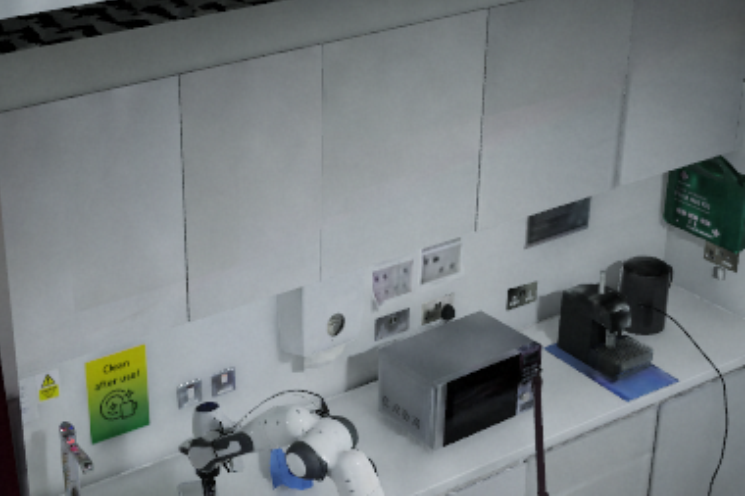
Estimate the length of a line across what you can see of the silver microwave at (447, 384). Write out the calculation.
Actual span ≈ 55.8 cm
Edges: (378, 410), (540, 349)
Span in pixels = √((540 - 378)² + (410 - 349)²) = 173 px
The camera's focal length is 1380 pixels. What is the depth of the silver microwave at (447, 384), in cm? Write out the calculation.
Distance = focal length · actual span / span in pixels = 1380 · 55.8 / 173 = 445.1 cm
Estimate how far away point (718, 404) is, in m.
4.88
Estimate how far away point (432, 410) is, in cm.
427.3
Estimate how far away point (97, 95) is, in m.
3.42
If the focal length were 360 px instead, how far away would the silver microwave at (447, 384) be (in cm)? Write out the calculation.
Distance = focal length · actual span / span in pixels = 360 · 55.8 / 173 = 116.1 cm
